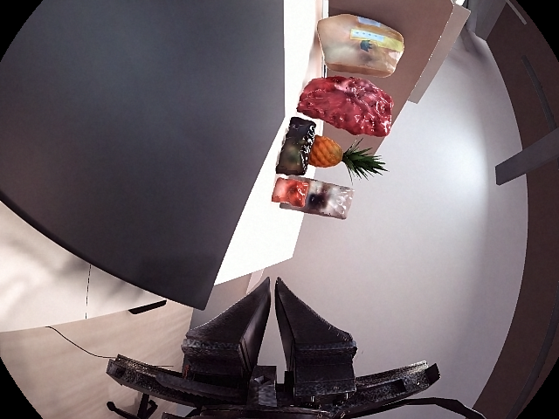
**Question:** How far from the tips of my gripper is the bumpy red block at pixel x=361, y=112? (in millimeters)
**Answer:** 399

**Question:** I'm trying to aim at the pineapple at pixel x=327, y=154 — tell me the sideways and up/down shift. (in millimeters) Count left and down as positive.
**Answer:** -108, -35

**Question:** Is the dark snack bag at pixel x=297, y=128 at a distance of less than 160 mm from the tips of the gripper fingers? Answer yes or no.
**Answer:** No.

**Question:** What horizontal-and-vertical displacement aligns the gripper with the surface at x=248, y=184? (in millimeters) Use signs: + is left and down.
**Answer:** 24, -51

**Question:** Vertically, in the gripper's view, how far is the surface at x=301, y=133 from the jaws' center line? (in millimeters) Use signs: + is down.
**Answer:** -83

**Question:** How far forward along the approach axis does the pineapple sit relative to the gripper's fingertips? (in millimeters)
**Answer:** 347

